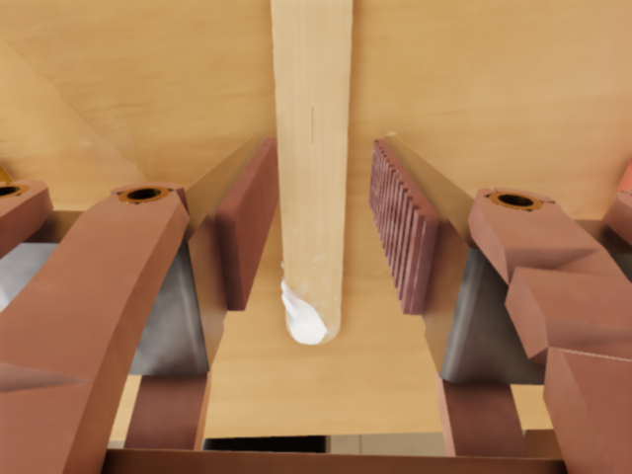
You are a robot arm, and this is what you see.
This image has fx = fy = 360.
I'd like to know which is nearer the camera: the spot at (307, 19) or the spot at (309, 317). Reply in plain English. Between the spot at (309, 317) and the spot at (307, 19), the nearer to the camera turns out to be the spot at (307, 19).
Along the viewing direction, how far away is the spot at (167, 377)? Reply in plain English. From the viewpoint of this photo, the spot at (167, 377) is 54 millimetres away.
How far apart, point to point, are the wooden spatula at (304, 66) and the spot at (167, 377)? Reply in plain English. distance from the wooden spatula at (304, 66) to the spot at (167, 377) is roughly 105 millimetres
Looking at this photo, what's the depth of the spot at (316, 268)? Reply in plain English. The spot at (316, 268) is at a depth of 157 millimetres.
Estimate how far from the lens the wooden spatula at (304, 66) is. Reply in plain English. The wooden spatula at (304, 66) is at a depth of 121 millimetres.
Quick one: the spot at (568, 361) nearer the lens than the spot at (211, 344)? yes
